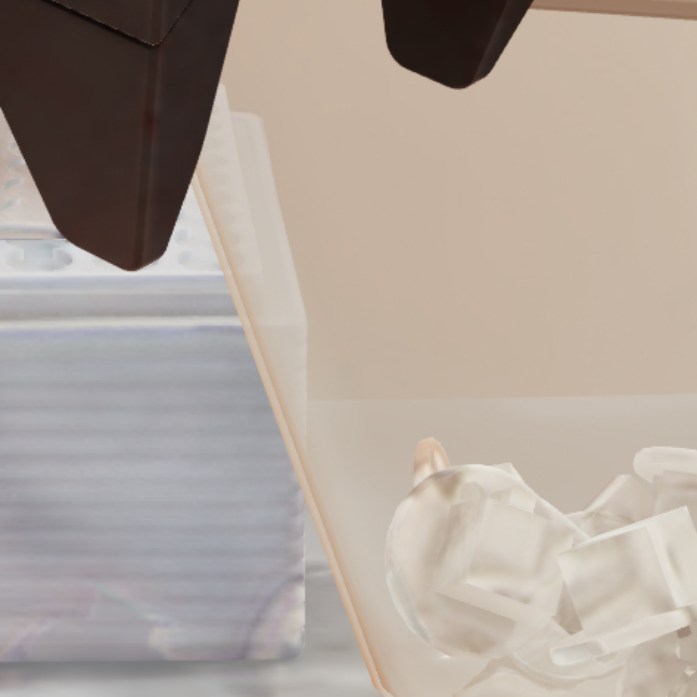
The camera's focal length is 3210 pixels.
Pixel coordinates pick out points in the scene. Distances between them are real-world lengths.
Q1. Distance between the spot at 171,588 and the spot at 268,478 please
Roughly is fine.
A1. Roughly 3 cm in a straight line.

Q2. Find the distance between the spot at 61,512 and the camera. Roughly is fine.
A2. That's 58 cm.

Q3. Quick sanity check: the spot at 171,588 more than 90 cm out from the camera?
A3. no

